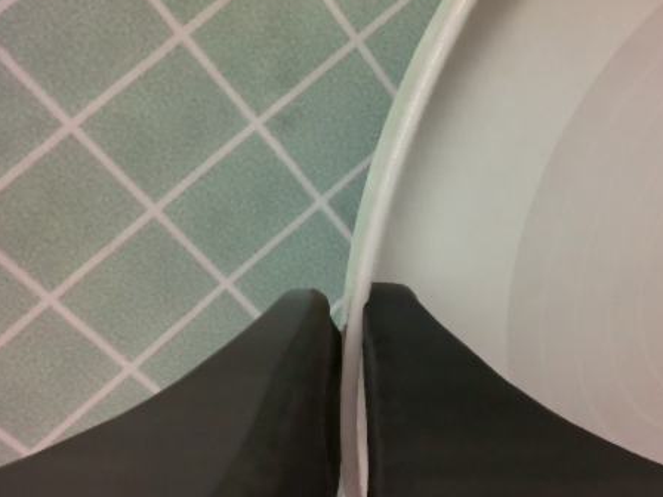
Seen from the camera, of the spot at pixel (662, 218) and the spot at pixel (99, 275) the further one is the spot at pixel (99, 275).
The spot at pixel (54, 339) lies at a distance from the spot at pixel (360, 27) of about 15.6 centimetres.
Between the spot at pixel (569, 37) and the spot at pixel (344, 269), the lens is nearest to the spot at pixel (569, 37).
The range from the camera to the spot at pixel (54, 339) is 26.8 centimetres.
